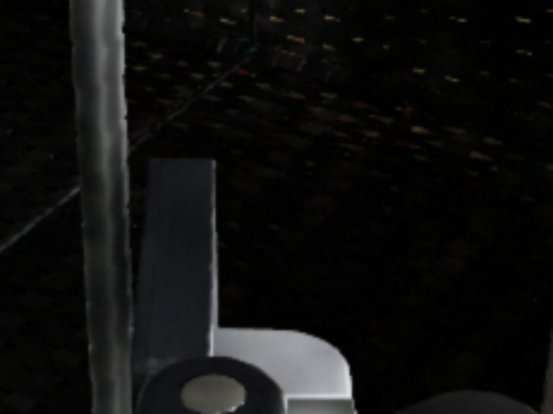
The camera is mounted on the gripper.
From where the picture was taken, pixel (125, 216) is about 15.8 centimeters away.
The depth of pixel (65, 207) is 45.5 centimeters.
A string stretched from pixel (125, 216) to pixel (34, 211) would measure 30.1 centimeters.
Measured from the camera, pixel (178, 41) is 54.5 centimeters away.
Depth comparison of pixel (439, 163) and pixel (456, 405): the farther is pixel (439, 163).
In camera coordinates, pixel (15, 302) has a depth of 41.6 centimeters.
